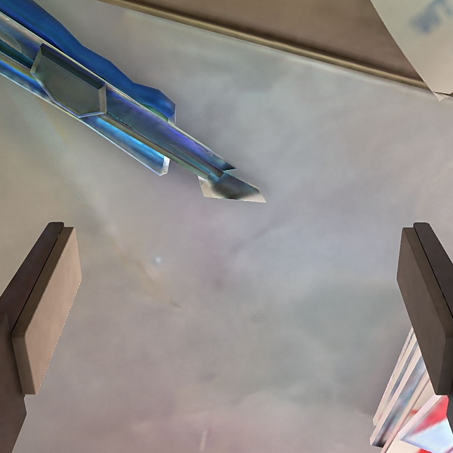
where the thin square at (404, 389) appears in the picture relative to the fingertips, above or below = below
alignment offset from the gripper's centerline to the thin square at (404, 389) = right: 82 millimeters, then down: 144 millimeters
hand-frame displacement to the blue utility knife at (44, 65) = left: 77 millimeters, then up: 26 millimeters, then forward: 98 millimeters
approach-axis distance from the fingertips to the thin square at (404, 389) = 103 millimeters
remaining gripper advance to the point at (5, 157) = 124 millimeters
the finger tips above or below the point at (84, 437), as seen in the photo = above
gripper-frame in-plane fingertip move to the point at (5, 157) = left: 109 millimeters, then down: 25 millimeters
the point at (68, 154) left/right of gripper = left
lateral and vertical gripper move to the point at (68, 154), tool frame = left: 79 millimeters, then down: 23 millimeters
